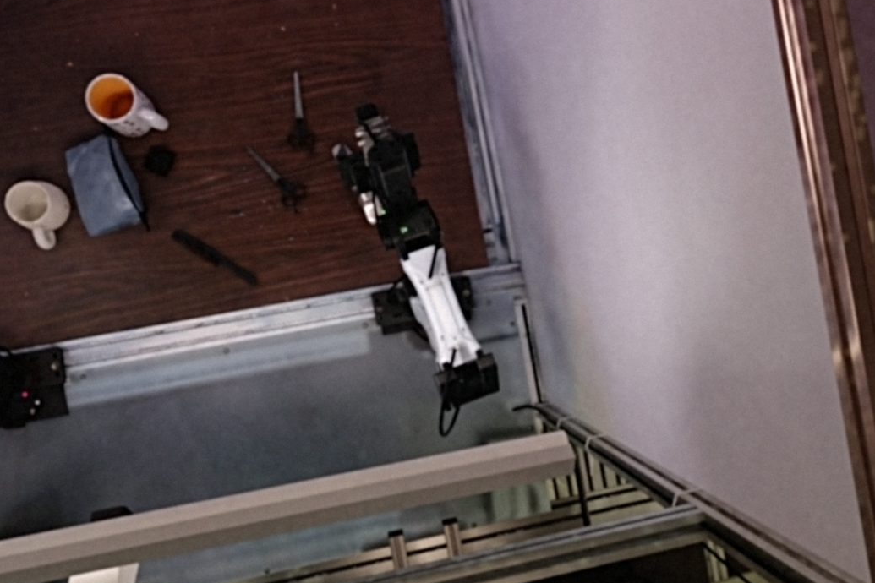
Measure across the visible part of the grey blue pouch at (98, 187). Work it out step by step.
Physical size ≈ 11.2 cm
Edge pixels: (76, 197), (132, 173)
Apparent size = √((132 − 76)² + (197 − 173)²) = 61 px
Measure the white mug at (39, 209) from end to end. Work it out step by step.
Physical size ≈ 9.3 cm
Edge pixels: (24, 225), (60, 189)
Apparent size = √((60 − 24)² + (225 − 189)²) = 51 px
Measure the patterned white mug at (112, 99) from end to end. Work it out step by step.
Physical size ≈ 13.3 cm
Edge pixels: (92, 81), (147, 131)
Apparent size = √((147 − 92)² + (131 − 81)²) = 74 px
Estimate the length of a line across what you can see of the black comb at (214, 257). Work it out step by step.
Physical size ≈ 18.6 cm
Edge pixels: (174, 231), (255, 284)
Apparent size = √((255 − 174)² + (284 − 231)²) = 97 px
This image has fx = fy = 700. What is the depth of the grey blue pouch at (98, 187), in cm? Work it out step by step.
Distance = focal length × physical size ÷ apparent size = 700 × 11.2 ÷ 61 = 128.5 cm
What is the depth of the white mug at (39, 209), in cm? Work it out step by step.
Distance = focal length × physical size ÷ apparent size = 700 × 9.3 ÷ 51 = 127.6 cm
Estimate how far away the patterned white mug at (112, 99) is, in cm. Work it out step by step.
Distance = focal length × physical size ÷ apparent size = 700 × 13.3 ÷ 74 = 125.8 cm
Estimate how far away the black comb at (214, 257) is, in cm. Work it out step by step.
Distance = focal length × physical size ÷ apparent size = 700 × 18.6 ÷ 97 = 134.2 cm
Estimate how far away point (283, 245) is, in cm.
138.9
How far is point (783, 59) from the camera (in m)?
0.443
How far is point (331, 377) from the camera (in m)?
1.395
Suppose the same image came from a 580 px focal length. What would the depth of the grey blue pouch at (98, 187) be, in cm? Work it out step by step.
Distance = focal length × physical size ÷ apparent size = 580 × 11.2 ÷ 61 = 106.5 cm
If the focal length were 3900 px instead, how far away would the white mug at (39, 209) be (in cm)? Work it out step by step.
Distance = focal length × physical size ÷ apparent size = 3900 × 9.3 ÷ 51 = 711.2 cm
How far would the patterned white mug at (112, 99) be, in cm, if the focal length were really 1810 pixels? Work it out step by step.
Distance = focal length × physical size ÷ apparent size = 1810 × 13.3 ÷ 74 = 325.3 cm
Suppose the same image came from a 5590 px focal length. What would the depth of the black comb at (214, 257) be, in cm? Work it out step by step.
Distance = focal length × physical size ÷ apparent size = 5590 × 18.6 ÷ 97 = 1071.9 cm
